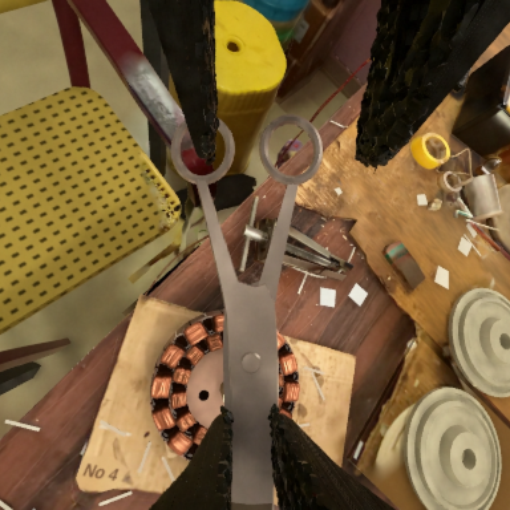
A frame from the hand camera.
Quick one: gripper-relative move to the metal bearing puller near 310,243, all three components? No need to be exact. -> Right by 3 in, up by 1 in, forward by 9 in.
Distance the end effector must still advance to draw even with the brown block? No need to be exact. -> 10 in.
Lateral offset, tool tip to the brown block? No need to be exact. -> Right by 8 in.
